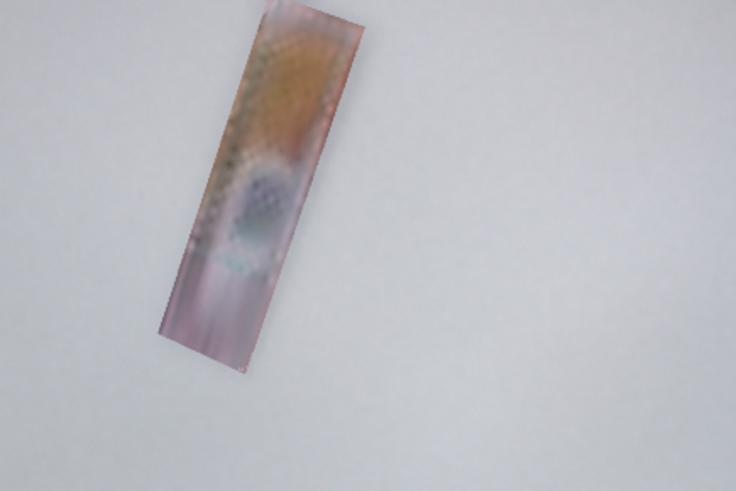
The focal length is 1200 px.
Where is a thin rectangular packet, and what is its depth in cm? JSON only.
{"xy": [261, 158], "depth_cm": 37.9}
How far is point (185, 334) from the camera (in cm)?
39.5
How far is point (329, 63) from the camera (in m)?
0.372
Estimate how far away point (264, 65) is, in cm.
37.8
